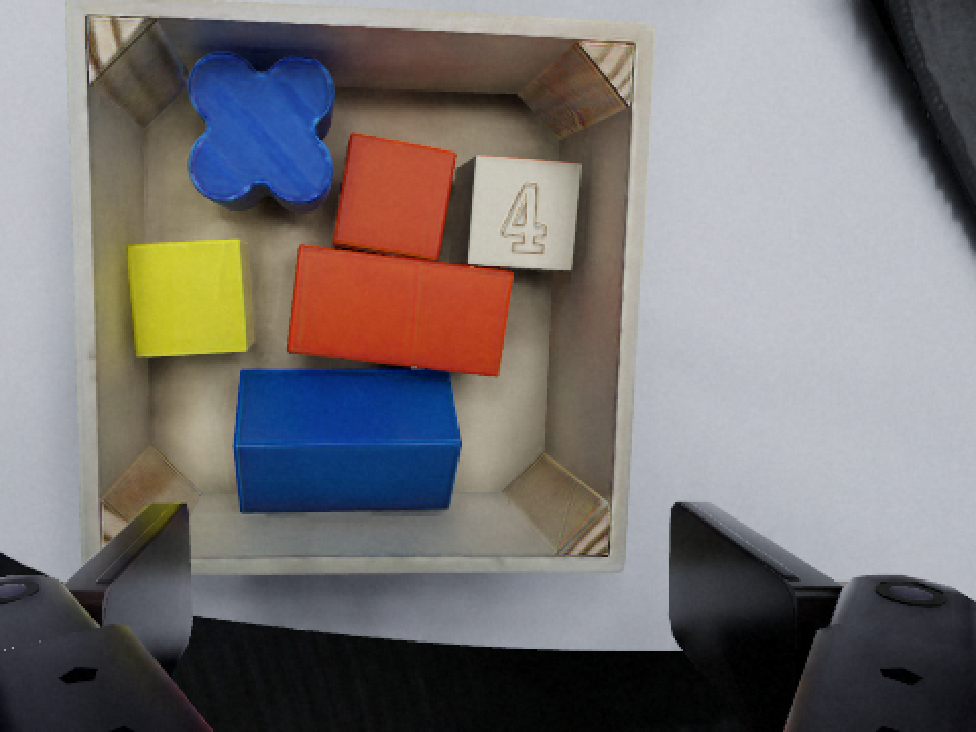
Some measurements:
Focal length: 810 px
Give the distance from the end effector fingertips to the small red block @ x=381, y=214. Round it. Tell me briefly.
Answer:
My estimate: 4 inches.
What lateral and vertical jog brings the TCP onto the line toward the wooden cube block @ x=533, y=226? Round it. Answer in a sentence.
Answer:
Go 1 inch to the right and 2 inches up.
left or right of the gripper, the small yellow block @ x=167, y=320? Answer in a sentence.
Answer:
Pretty sure it's left.
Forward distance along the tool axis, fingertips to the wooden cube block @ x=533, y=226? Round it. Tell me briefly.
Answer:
3 inches ahead.
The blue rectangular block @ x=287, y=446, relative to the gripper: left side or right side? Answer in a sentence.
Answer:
For the blue rectangular block @ x=287, y=446, it's left.
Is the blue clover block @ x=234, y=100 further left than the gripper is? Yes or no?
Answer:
Yes
